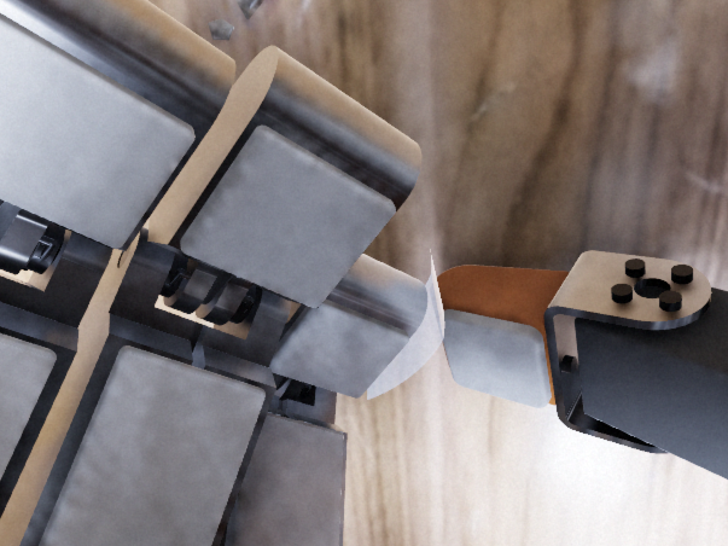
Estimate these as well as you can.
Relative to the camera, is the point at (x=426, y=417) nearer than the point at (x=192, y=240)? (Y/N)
N
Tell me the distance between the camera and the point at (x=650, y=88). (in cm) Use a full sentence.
The camera is separated from the point at (x=650, y=88) by 14.4cm.
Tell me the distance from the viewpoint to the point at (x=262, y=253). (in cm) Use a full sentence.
The point at (x=262, y=253) has a depth from the camera of 9.5cm.
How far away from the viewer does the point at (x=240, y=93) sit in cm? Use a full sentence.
Seen from the camera, the point at (x=240, y=93) lies at a depth of 9.3cm.
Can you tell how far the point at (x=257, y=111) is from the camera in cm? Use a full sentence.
The camera is separated from the point at (x=257, y=111) by 8.4cm.
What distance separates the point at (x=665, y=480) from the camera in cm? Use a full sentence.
In this image, the depth of the point at (x=665, y=480) is roughly 17.6cm.
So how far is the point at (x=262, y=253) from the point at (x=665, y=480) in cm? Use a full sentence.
In the real scene, the point at (x=262, y=253) and the point at (x=665, y=480) are separated by 14.4cm, point to point.
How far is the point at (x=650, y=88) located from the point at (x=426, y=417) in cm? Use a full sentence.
A string stretched from the point at (x=650, y=88) to the point at (x=426, y=417) would measure 10.9cm.
